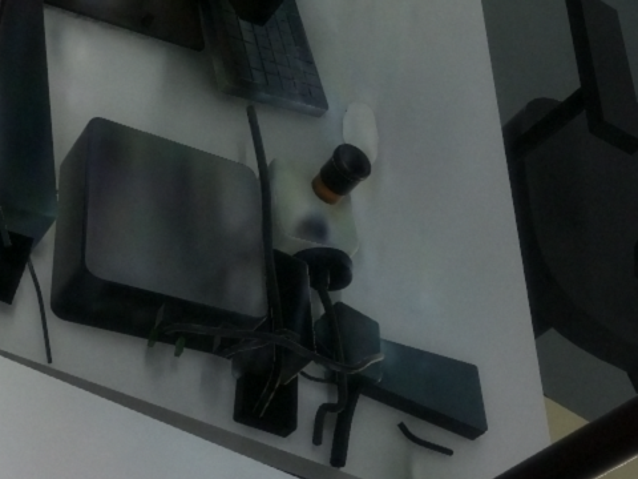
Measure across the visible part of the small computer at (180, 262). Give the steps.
True size: about 23.8 cm
Edge pixels: (105, 118), (261, 416)
Size in pixels = sqrt((261 - 105)^2 + (416 - 118)^2) = 336 px
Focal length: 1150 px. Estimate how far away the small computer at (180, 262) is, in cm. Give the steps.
Distance from the camera = focal length * true size / size in pixels = 1150 * 23.8 / 336 = 81.5 cm
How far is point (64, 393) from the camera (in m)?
0.710
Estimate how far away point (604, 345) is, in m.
1.589
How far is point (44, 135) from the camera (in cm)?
79.0
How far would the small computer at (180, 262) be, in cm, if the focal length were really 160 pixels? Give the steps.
Distance from the camera = focal length * true size / size in pixels = 160 * 23.8 / 336 = 11.3 cm
